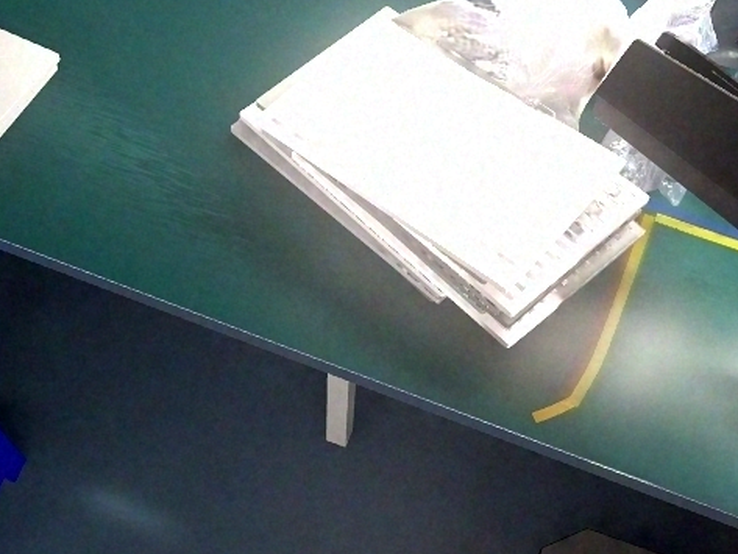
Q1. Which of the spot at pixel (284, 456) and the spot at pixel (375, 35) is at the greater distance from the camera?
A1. The spot at pixel (284, 456)

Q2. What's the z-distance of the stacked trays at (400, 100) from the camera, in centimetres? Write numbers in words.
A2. One hundred forty-two centimetres

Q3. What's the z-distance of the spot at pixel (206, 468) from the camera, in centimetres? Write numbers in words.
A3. Two hundred four centimetres

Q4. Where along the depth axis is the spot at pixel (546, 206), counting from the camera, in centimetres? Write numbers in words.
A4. One hundred thirty-two centimetres

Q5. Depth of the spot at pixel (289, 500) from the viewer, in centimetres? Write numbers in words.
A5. Two hundred one centimetres

